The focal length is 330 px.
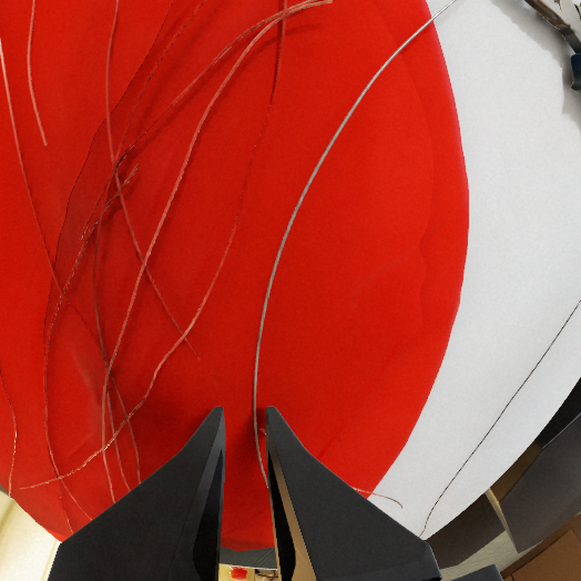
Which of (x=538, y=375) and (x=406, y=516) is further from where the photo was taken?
(x=406, y=516)

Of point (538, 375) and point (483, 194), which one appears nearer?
point (483, 194)

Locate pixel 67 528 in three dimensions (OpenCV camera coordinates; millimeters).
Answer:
(-157, 170, 149)

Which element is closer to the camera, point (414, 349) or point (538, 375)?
point (414, 349)

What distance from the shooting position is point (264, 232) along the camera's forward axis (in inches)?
3.70

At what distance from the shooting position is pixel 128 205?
0.281 feet

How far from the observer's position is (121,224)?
88 millimetres

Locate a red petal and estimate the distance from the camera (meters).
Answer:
(355,333), 0.110 meters

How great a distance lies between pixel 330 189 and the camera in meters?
0.091

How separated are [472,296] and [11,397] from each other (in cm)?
20.4

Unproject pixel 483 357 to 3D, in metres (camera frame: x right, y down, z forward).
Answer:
(0.089, 0.030, 0.130)

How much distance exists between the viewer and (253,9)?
68mm

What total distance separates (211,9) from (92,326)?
0.109 m

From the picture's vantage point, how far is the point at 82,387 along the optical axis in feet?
0.353

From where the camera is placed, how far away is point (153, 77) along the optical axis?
73mm

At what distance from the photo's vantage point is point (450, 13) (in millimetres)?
75

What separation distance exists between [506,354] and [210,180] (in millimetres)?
148

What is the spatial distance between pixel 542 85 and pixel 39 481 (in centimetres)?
31.9
